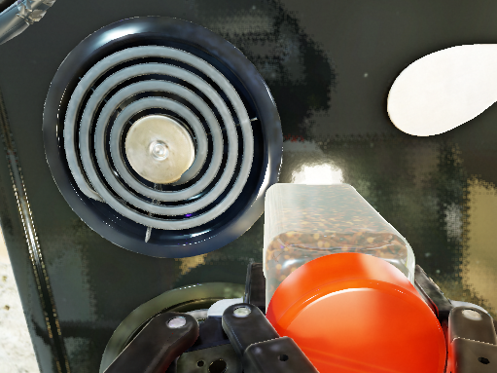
- How far is the stove burner coil near (177, 162) beyond where the jaws currently end, along the gripper axis? Roughly is fine.
- 6 inches
- Does the wooden spoon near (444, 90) lie on the left-hand or right-hand side of the gripper?
- right
- Which way must you shift to be aligned with the stove burner coil near (177, 162): left or right?
- left
- To aim the TCP right at the wooden spoon, is that up or down in the image?
- up
- How far should the end effector advance along its axis to be level with the wooden spoon? Roughly is fine.
- 6 inches
